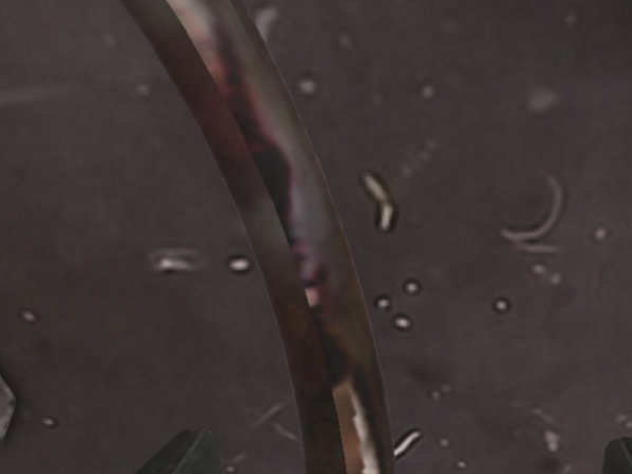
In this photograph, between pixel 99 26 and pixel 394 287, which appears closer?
pixel 99 26

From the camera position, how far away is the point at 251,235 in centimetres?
12.8

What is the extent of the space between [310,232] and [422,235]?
0.084m

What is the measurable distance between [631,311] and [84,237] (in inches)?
7.77

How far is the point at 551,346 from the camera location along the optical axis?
0.210m

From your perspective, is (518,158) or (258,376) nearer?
(518,158)

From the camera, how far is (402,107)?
17.8 centimetres

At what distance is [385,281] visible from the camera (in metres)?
0.212

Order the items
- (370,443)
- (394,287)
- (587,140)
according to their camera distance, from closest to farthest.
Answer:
1. (370,443)
2. (587,140)
3. (394,287)

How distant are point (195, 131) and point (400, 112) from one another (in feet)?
0.215

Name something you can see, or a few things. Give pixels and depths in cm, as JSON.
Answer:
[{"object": "curved brown handlebar", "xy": [224, 100], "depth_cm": 11.2}]

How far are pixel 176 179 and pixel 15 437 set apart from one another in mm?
144

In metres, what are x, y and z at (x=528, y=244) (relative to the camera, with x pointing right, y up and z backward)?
(0.076, -0.003, -0.192)

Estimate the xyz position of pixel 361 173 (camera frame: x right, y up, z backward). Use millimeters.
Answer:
(16, 21, -191)

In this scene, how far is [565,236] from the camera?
7.35 inches

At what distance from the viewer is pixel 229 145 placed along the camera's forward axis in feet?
0.381

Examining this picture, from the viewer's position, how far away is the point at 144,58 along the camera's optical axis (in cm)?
18.5

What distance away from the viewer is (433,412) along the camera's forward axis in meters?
0.240
